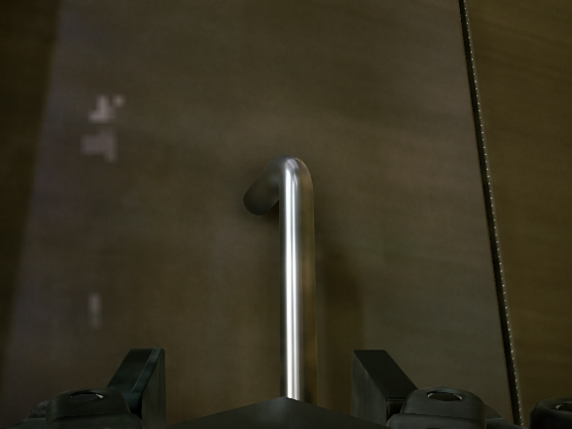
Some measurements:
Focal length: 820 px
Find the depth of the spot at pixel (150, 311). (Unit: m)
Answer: approximately 0.193 meters
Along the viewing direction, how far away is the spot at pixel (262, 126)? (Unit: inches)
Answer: approximately 9.1 inches
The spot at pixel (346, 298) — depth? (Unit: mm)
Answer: approximately 216 millimeters
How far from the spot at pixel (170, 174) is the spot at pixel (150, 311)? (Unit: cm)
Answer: approximately 3.8 centimeters
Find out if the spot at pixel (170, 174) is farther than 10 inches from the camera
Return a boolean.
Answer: false
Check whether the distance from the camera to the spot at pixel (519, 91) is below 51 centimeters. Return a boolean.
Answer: true
